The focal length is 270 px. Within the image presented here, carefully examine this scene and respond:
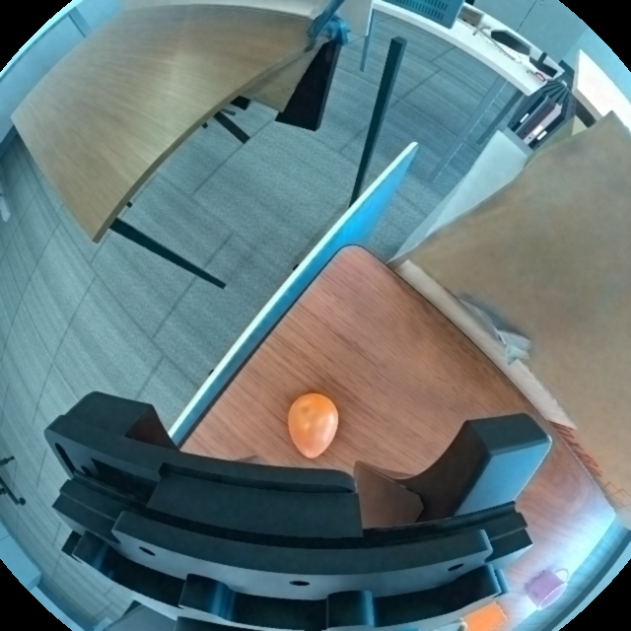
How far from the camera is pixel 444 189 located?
3.040 feet

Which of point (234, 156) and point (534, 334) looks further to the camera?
point (234, 156)

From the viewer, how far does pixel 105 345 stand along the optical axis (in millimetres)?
878

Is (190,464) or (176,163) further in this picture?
(176,163)

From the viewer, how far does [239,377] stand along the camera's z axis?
0.183m

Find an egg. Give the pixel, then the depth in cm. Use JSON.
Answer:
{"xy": [315, 411], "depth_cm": 15.3}

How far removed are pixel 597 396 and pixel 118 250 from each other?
130.8cm

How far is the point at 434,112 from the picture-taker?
3.152 ft

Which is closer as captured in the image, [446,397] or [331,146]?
[446,397]

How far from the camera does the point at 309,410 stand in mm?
153

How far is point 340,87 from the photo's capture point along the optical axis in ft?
3.176

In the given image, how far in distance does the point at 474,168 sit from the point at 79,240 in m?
1.469

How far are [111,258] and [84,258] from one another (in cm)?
19.3

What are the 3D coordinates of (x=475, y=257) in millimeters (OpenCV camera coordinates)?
(74, -27, 111)

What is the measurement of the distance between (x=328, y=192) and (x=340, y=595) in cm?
102.0

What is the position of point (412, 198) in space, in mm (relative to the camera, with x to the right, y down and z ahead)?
(364, -438, 922)

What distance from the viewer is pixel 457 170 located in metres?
0.935

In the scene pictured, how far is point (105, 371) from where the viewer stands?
2.854ft
